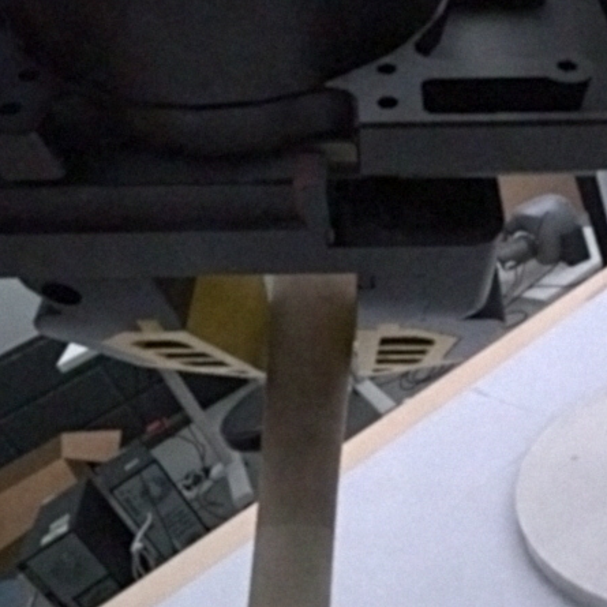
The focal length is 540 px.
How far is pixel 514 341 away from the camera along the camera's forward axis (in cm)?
60.0

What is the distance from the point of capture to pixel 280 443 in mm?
123

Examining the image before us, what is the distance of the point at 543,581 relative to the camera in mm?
270

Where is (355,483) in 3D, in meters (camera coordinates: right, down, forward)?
(0.045, 0.157, 0.458)

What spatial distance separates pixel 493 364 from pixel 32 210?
1.849 ft

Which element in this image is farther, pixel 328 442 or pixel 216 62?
pixel 328 442

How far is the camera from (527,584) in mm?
274

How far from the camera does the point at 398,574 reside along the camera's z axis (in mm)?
331

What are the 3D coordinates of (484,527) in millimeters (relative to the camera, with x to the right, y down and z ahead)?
(118, 146, 330)

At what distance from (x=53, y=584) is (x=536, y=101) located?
174.7 centimetres

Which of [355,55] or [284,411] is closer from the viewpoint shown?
[355,55]

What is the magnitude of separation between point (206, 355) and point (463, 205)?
0.070m

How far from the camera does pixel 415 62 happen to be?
0.206 feet

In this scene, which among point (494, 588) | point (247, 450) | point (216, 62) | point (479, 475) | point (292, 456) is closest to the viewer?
point (216, 62)

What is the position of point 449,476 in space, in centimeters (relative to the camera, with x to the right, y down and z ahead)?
(11.3, 13.5, 39.9)

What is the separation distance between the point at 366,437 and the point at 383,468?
112mm

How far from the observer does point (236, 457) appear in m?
1.987

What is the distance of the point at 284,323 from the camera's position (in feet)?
0.471

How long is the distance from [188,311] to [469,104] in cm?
5.8

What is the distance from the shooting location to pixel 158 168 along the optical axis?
0.068 m

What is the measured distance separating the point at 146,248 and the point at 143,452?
185.3cm

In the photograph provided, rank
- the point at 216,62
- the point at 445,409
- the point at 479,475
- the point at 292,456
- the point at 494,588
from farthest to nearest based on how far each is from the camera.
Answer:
1. the point at 445,409
2. the point at 479,475
3. the point at 494,588
4. the point at 292,456
5. the point at 216,62
